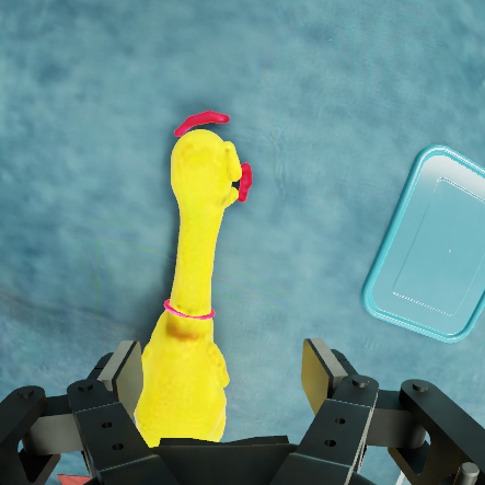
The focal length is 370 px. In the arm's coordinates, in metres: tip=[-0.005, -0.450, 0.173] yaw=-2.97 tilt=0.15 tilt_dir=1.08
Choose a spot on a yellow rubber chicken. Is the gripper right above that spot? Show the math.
Yellow rubber chicken: pixel (188, 412)
Going straight down, the gripper lands at: (236, 267)
Error right in the picture ≈ -0.032 m
Error up in the picture ≈ -0.089 m
Picture right, in the arm's axes = (cos(yaw), sin(yaw)) = (cos(-2.97), sin(-2.97)) = (-0.985, -0.171)
Picture up, in the arm's axes = (-sin(yaw), cos(yaw)) = (0.171, -0.985)
Move = error right · picture right + error up · picture up = -0.032 · (-0.985, -0.171) + (-0.089) · (0.171, -0.985) = (0.016, 0.093) m
Target = tip + move = (-0.005, -0.450) + (0.016, 0.093) = (0.011, -0.357) m
Length of the move = √(0.016² + 0.093²) = 0.094 m
Lined up (within 0.02 m)? 0.094 ≥ 0.02, so no
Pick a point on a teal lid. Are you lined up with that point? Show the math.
Teal lid: pixel (443, 209)
Going straight down, the gripper lands at: (236, 267)
Error right in the picture ≈ 0.153 m
Error up in the picture ≈ 0.051 m
Picture right, in the arm's axes = (cos(yaw), sin(yaw)) = (cos(-2.97), sin(-2.97)) = (-0.985, -0.171)
Picture up, in the arm's axes = (-sin(yaw), cos(yaw)) = (0.171, -0.985)
Move = error right · picture right + error up · picture up = 0.153 · (-0.985, -0.171) + 0.051 · (0.171, -0.985) = (-0.142, -0.076) m
Target = tip + move = (-0.005, -0.450) + (-0.142, -0.076) = (-0.147, -0.526) m
Length of the move = √((-0.142)² + (-0.076)²) = 0.161 m
Lined up (within 0.02 m)? 0.161 ≥ 0.02, so no
